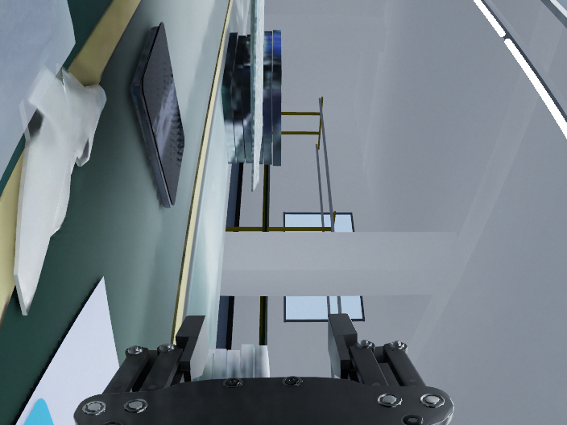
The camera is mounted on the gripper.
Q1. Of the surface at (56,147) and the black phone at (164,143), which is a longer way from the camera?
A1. black phone at (164,143)

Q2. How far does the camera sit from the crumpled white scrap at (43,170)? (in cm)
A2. 25.3

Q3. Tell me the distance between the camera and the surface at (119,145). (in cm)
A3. 42.9

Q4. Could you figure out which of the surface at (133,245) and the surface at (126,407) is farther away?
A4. surface at (133,245)

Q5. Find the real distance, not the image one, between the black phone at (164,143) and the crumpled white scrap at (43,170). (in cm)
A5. 30.0

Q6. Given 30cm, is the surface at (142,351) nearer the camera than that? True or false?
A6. true

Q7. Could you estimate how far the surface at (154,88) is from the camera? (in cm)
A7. 49.2

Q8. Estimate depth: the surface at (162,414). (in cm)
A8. 10.6

